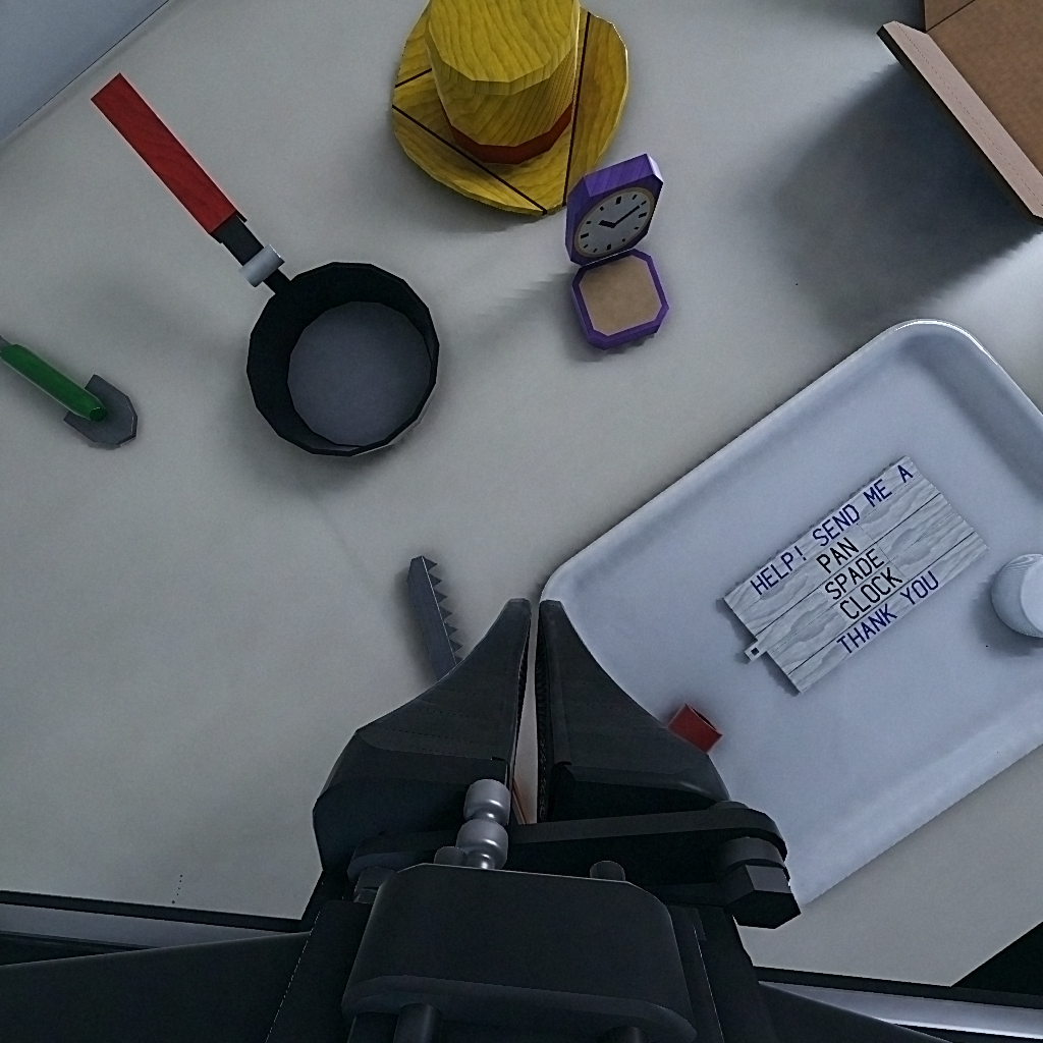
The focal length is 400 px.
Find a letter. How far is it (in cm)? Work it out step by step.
Location: (800, 598)
Endpoints: (810, 528), (888, 628)
Span in pixels = √((888 − 810)² + (628 − 528)²) = 127 px
Real span ≈ 6.1 cm
Distance from the camera = focal length × real span ÷ span in pixels = 400 × 6.1 ÷ 127 = 19.2 cm
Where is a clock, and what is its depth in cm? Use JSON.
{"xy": [600, 200], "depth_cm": 17.6}
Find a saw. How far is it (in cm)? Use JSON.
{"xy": [436, 629], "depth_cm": 21.3}
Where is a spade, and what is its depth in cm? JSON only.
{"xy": [102, 415], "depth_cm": 23.5}
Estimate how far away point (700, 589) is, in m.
0.21
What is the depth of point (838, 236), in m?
0.22
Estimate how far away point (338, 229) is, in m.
0.24
